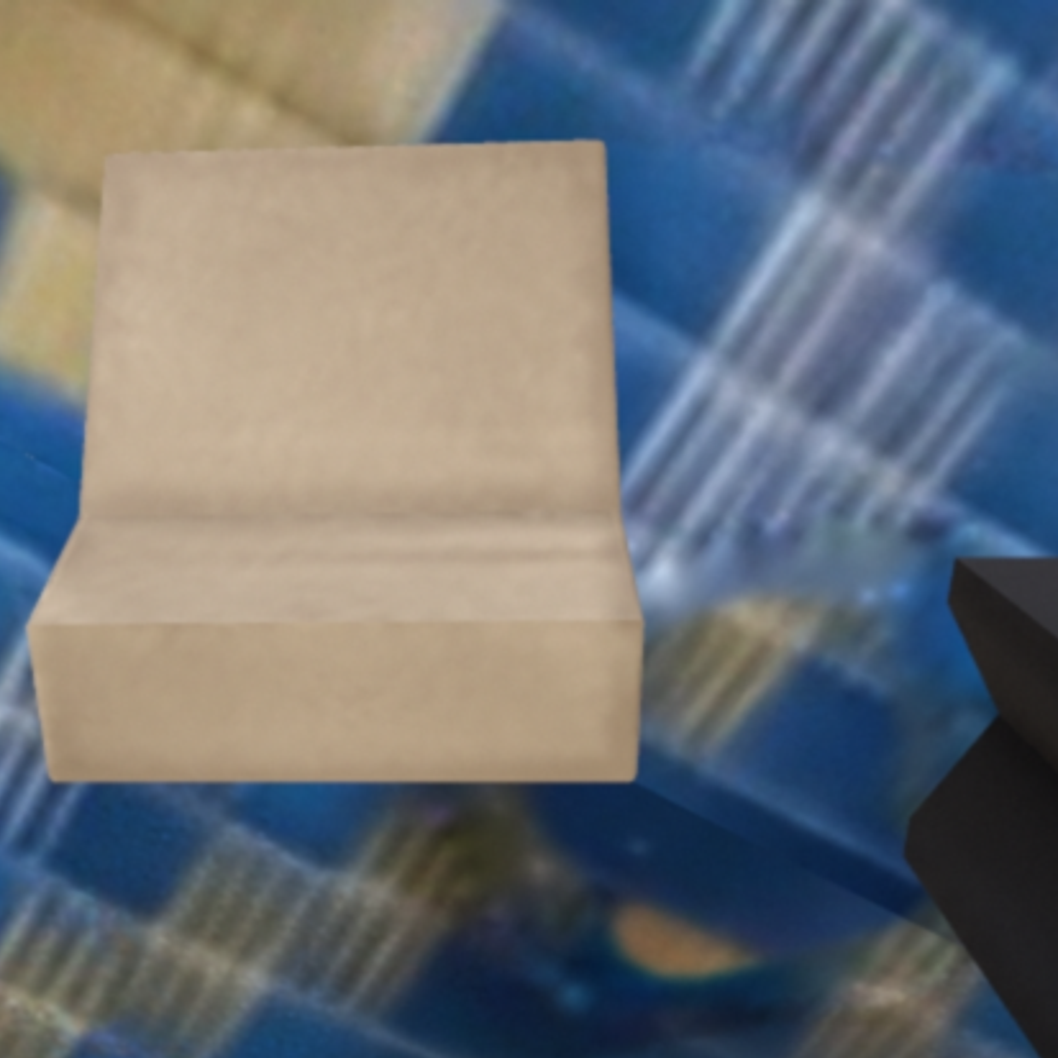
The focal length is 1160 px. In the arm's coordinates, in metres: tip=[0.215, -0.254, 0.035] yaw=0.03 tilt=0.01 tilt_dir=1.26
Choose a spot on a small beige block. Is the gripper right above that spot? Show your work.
Small beige block: at (288, 593)
Going straight down, the gripper lands at: (354, 603)
Error right in the picture: about -0.006 m
Error up in the picture: about 0.000 m
Picture right, in the arm's axes = (cos(yaw), sin(yaw)) = (cos(0.03), sin(0.03)) = (1.000, 0.030)
Picture up, in the arm's axes = (-sin(yaw), cos(yaw)) = (-0.030, 1.000)
Move = error right * picture right + error up * picture up = -0.006 * (1.000, 0.030) + 0.000 * (-0.030, 1.000) = (-0.006, 0.000) m
New position = tip + move = (0.215, -0.254) + (-0.006, 0.000) = (0.209, -0.254) m
Distance to move = sqrt((-0.006)^2 + 0.000^2) = 0.006 m
Lined up (within 0.02 m)? 0.006 < 0.02, so yes
